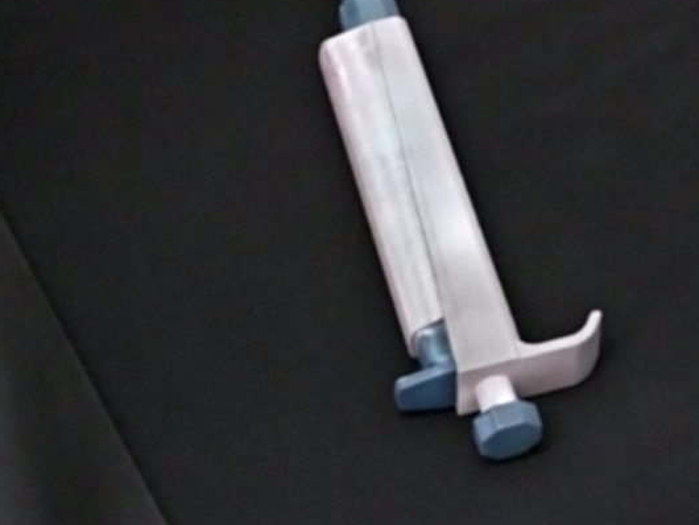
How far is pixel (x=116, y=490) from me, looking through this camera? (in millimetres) 1142
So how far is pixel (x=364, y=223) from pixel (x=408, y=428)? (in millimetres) 68
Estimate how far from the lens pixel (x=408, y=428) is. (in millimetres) 1097
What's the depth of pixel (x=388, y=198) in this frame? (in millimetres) 1112
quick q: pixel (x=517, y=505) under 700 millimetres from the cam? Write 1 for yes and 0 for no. 0
